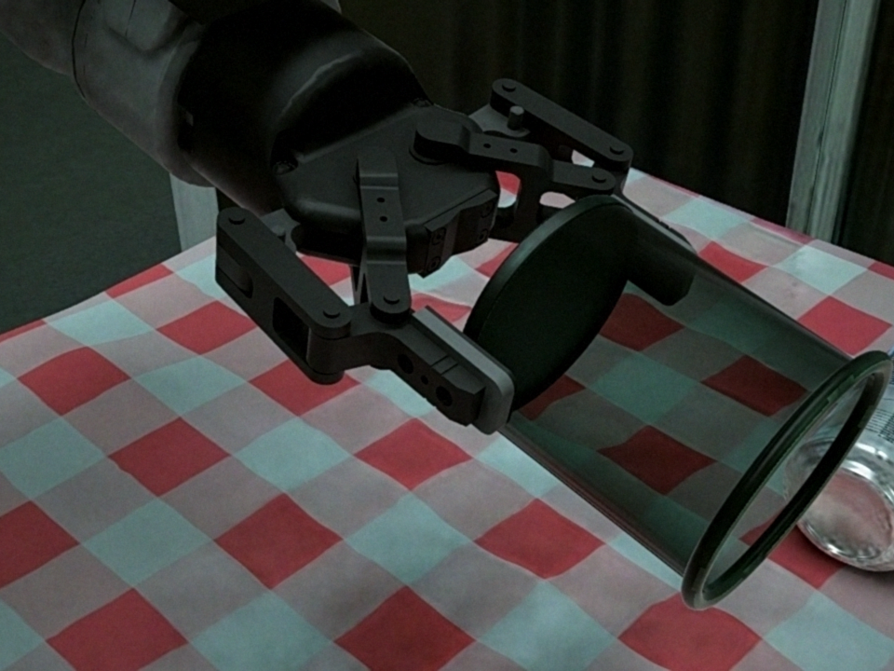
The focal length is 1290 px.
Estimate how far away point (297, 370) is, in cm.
66.0
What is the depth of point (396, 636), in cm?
51.7
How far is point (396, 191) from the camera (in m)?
0.403
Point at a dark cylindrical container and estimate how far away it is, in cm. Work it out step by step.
Position in the image: (624, 381)
Endpoints: (571, 489), (737, 282)
Size in pixels = √((737 − 571)² + (489 − 282)²) = 265 px
Physical size ≈ 7.6 cm
Distance = focal length × physical size ÷ size in pixels = 1290 × 7.6 ÷ 265 = 37.0 cm
